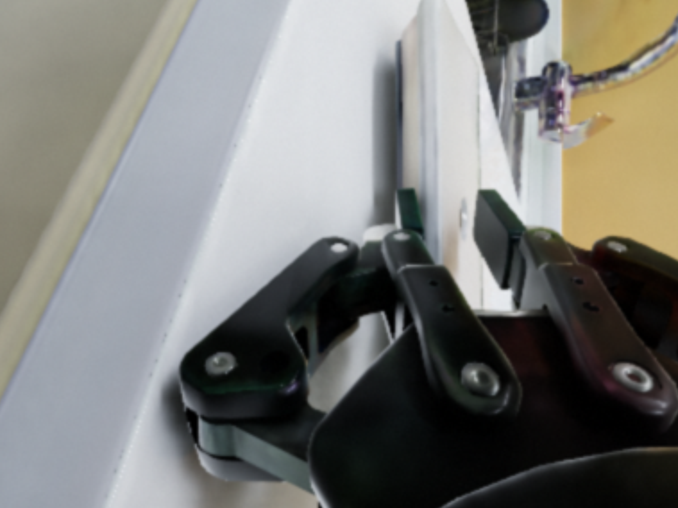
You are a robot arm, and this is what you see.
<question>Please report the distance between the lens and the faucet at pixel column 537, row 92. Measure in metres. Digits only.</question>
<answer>0.610</answer>
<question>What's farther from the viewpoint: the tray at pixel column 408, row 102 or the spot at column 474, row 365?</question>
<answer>tray at pixel column 408, row 102</answer>
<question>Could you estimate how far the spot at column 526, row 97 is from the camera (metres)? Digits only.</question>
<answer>0.619</answer>
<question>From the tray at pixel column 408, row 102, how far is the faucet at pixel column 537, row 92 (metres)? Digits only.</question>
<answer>0.552</answer>
